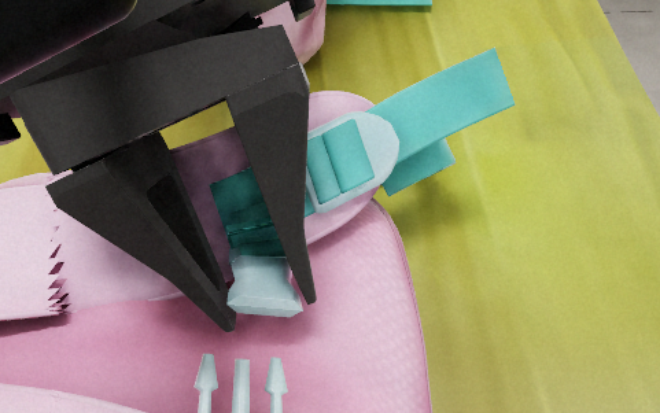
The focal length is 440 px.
The spot at (538,244) and the spot at (284,386): which one is nearer to the camera? Reply in plain English. Between the spot at (538,244) and the spot at (284,386), the lens is nearest to the spot at (284,386).
Given 200 mm, is the spot at (21,409) nearer the camera than that? Write 1 for yes and 0 for no. 1
Straight-line distance, the spot at (3,297) to the spot at (538,244)? Reply in plain English. Taking depth into account, the spot at (3,297) and the spot at (538,244) are 263 mm apart.
Find the depth of the spot at (221,0). Reply in plain English. The spot at (221,0) is at a depth of 118 mm.
